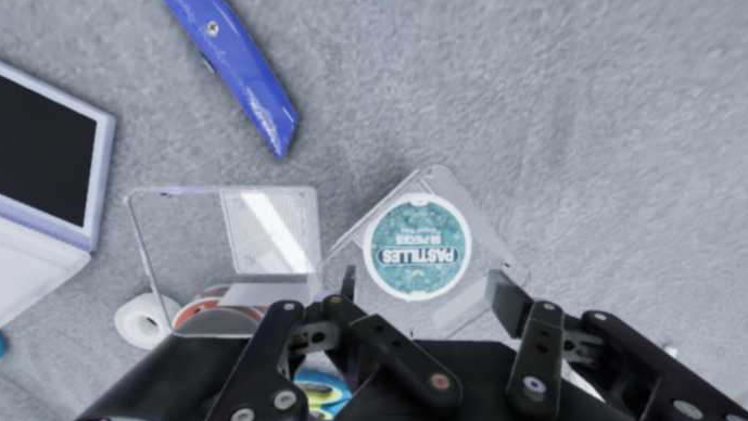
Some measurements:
Relative to my fingertips, how far to the side is the blue box cutter @ column 199, row 8? Give it in centimeters.
Centering the tool tip on the blue box cutter @ column 199, row 8 calls for a sideways translation of 13.8 cm to the left.
Please report the up or down distance, in the wrist camera image, between the gripper's pointing line and the spot at column 377, row 153. Give it in centimeters.
In the wrist view, the vertical jog that puts the tool tip in line with the spot at column 377, row 153 is 7.1 cm up.
how much left or right till im lined up with the spot at column 1, row 40
Give it in centimeters.
The arm's lateral step to align the jaws with the spot at column 1, row 40 is 28.5 cm to the left.
Moving forward 3 cm along where it's aimed, does the hand stay short of the blue box cutter @ column 199, row 8?
Yes.
You're looking through the wrist camera. How would you move to aim straight at the spot at column 242, row 42? Give it in centimeters.
The sideways and vertical offset from the gripper's axis to the spot at column 242, row 42 is 11.5 cm to the left and 13.9 cm up.
How much left-right adjustment before the fingers are lined up with the spot at column 377, row 153? Give it in centimeters.
Centering the tool tip on the spot at column 377, row 153 calls for a sideways translation of 2.6 cm to the left.
